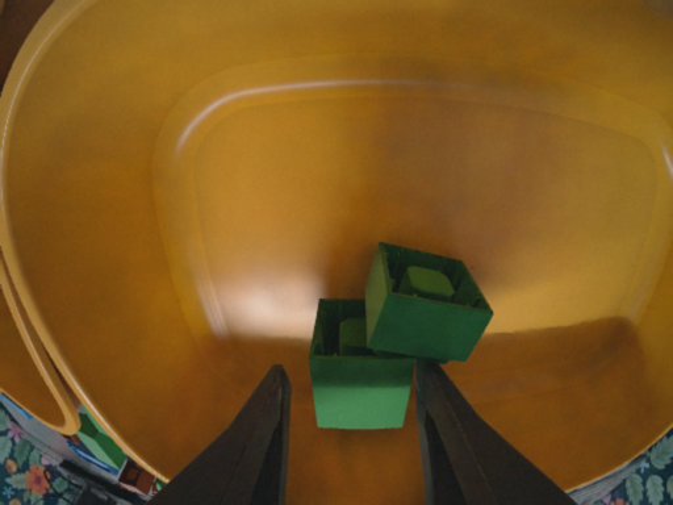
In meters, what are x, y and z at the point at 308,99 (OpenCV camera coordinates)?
(-0.009, -0.046, 0.086)

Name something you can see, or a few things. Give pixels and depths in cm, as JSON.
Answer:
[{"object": "small green toy brick", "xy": [397, 307], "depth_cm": 7.7}]

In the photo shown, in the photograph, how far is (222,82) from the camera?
8.0cm

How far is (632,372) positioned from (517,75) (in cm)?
15.9

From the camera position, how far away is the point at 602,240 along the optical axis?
97mm

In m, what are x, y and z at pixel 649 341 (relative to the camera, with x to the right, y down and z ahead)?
(0.163, 0.046, 0.096)

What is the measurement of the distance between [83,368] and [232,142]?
0.083 m

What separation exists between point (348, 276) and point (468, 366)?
0.074 metres

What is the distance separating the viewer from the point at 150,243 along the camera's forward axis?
0.307ft

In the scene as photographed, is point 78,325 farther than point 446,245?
No

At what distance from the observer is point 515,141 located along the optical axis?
86 mm

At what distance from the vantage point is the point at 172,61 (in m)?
0.058

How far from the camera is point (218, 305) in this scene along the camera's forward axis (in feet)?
0.396

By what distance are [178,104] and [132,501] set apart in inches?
21.36

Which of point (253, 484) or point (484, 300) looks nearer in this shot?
point (253, 484)

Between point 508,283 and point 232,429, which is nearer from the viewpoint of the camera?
point 232,429

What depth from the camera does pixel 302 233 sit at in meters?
0.104

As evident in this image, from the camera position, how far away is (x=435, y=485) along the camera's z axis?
7.3cm
